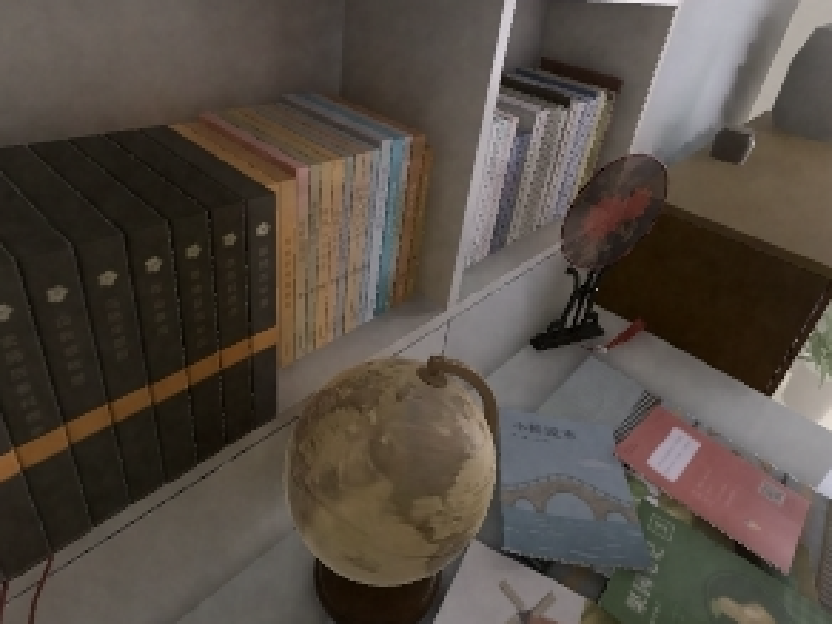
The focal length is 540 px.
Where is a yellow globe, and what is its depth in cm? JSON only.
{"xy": [371, 497], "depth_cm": 41.4}
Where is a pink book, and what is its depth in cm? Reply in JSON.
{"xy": [747, 491], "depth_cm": 73.5}
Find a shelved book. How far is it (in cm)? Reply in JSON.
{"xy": [158, 289], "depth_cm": 34.9}
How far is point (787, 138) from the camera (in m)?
1.61
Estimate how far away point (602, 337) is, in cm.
100.7
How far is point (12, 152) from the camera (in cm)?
38.5
